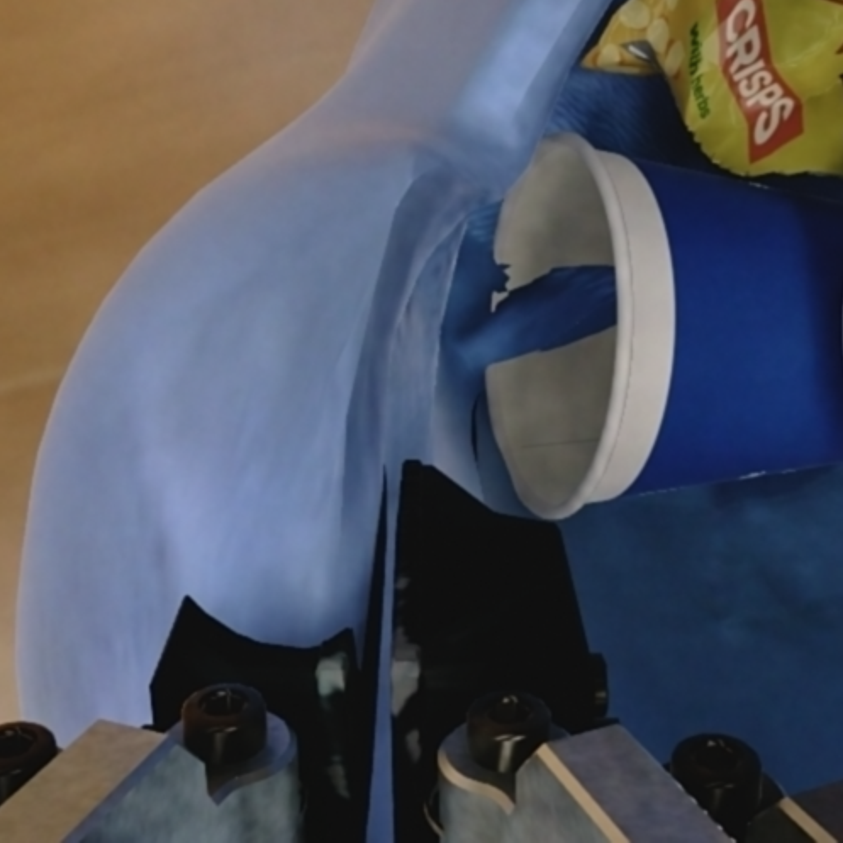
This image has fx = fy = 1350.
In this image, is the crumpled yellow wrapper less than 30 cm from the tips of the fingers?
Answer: yes
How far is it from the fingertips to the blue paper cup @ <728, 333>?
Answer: roughly 14.2 cm
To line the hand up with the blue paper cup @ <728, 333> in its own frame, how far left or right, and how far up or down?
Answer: right: 6.5 cm, down: 2.0 cm
